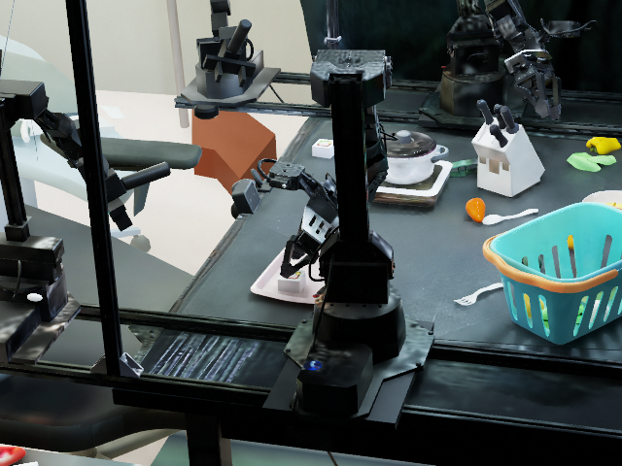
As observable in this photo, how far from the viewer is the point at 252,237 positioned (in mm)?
2479

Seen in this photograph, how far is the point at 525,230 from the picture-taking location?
2.19m

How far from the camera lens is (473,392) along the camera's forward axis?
2025mm

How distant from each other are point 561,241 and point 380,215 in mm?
400

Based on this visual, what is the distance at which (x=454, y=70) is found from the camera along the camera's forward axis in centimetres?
284.3

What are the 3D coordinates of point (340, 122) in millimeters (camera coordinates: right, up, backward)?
(38, 143, -1887)

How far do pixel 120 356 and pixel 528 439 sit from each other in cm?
58.5

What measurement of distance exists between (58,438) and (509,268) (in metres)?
0.82

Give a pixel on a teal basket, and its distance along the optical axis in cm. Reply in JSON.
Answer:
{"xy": [540, 235], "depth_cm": 221.3}

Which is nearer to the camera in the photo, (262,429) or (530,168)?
(262,429)

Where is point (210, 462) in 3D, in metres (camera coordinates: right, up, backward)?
(-0.146, -0.334, -2.116)

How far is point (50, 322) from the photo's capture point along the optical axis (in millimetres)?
2192

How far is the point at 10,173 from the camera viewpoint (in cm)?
210.7

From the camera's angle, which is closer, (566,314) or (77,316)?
(566,314)

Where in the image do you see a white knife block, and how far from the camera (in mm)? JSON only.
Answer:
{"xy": [503, 175], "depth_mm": 2557}

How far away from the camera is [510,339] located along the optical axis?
2.15m

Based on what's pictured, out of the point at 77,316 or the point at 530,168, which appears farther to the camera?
the point at 530,168

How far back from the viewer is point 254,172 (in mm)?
2625

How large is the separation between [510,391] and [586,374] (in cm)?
11.5
